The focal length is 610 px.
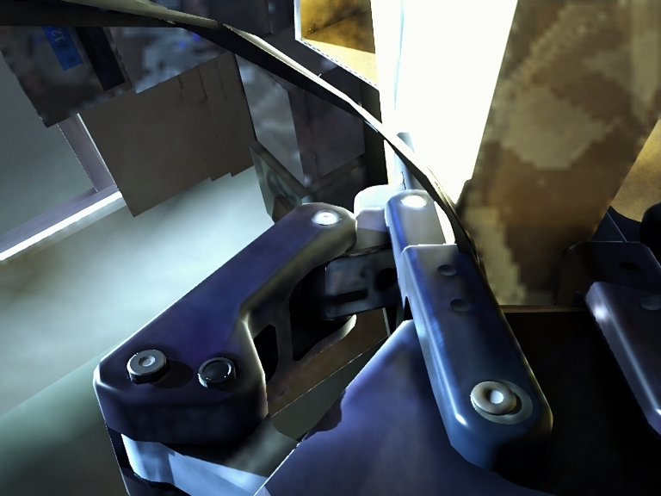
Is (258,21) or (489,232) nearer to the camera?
(489,232)

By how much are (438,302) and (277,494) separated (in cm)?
3.5

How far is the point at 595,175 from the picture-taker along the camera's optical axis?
94mm

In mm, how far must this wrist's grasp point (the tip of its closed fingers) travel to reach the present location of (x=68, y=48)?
1450

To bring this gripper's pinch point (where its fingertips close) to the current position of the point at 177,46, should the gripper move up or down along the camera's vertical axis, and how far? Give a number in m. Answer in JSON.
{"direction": "up", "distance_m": 0.486}

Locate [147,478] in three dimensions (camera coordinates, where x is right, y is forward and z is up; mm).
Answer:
(-27, 90, -34)

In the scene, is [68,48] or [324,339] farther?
[68,48]

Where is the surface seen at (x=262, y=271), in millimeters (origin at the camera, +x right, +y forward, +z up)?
(-12, 105, -4)

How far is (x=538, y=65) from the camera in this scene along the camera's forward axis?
7.7 cm

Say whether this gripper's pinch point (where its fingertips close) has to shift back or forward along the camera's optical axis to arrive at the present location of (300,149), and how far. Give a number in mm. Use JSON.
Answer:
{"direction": "forward", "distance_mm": 1841}

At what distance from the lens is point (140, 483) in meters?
0.09

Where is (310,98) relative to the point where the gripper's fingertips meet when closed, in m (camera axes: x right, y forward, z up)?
(-0.096, 1.737, 0.441)

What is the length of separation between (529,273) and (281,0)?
65.41 inches

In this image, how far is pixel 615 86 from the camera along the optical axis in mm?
80

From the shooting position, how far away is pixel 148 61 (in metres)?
1.53

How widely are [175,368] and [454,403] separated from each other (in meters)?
0.04

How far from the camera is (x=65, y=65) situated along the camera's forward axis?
1421mm

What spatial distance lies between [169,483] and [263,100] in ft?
6.66

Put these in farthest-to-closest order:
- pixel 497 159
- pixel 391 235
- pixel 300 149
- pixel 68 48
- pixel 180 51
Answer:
pixel 300 149 > pixel 180 51 > pixel 68 48 > pixel 391 235 > pixel 497 159

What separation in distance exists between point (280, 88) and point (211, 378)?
1.85 metres

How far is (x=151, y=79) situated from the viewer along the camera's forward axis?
5.134 feet

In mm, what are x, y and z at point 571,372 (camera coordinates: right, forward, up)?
(34, 87, -18)

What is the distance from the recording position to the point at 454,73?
4.01 inches

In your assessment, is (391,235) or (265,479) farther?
(391,235)

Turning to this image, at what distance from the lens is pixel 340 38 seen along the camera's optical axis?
0.35 m

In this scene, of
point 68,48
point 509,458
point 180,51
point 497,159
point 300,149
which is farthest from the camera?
point 300,149

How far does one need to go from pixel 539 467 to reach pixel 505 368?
12 mm
